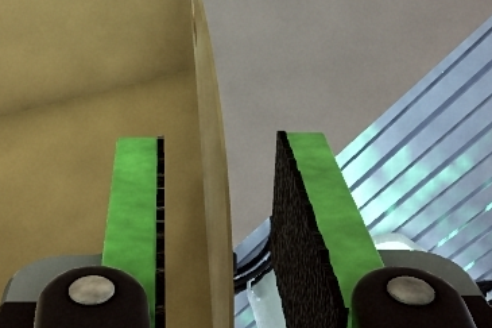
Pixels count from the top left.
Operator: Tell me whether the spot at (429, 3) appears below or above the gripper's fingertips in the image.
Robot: Above.
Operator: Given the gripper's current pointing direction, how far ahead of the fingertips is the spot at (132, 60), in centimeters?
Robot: About 7.9 cm.
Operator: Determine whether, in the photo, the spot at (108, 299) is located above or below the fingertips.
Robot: Below.
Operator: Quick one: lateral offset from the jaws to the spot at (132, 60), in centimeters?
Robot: Left: 1.7 cm.
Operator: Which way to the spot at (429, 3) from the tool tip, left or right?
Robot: Right.
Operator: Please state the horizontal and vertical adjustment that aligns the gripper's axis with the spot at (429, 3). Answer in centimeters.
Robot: Right: 10.3 cm, down: 2.4 cm.
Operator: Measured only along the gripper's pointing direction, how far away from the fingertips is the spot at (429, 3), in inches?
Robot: About 8.0 in.
